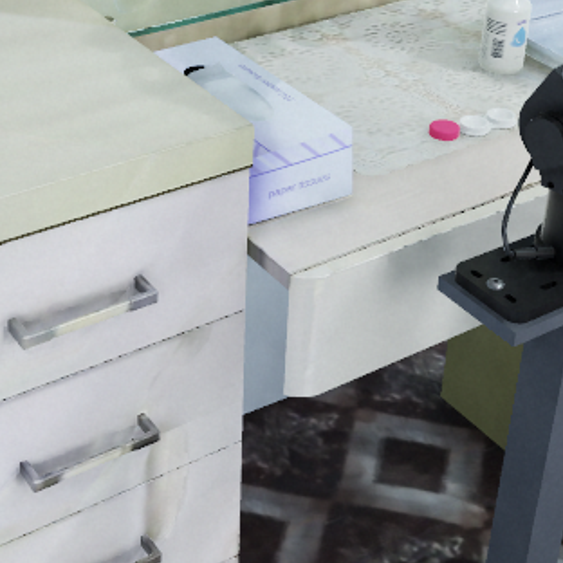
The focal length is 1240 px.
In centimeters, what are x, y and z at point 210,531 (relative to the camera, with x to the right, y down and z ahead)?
(-6.4, 22.0, 113.3)

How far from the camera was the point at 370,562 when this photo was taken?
5.337ft

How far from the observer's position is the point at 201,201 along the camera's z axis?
0.931 m

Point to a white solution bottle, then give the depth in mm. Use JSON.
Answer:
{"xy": [507, 56], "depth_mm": 1236}

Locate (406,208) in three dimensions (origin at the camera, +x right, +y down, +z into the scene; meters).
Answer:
(0.104, -0.062, 1.034)

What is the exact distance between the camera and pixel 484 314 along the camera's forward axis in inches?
35.30

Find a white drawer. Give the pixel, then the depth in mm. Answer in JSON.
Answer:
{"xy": [161, 275], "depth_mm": 945}

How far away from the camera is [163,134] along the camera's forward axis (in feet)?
2.971

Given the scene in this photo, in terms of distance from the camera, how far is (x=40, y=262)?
0.870m

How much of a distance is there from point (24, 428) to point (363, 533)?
81.3cm

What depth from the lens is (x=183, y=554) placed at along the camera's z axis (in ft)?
3.696

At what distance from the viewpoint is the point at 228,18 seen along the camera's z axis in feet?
4.181

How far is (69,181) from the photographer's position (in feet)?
2.789
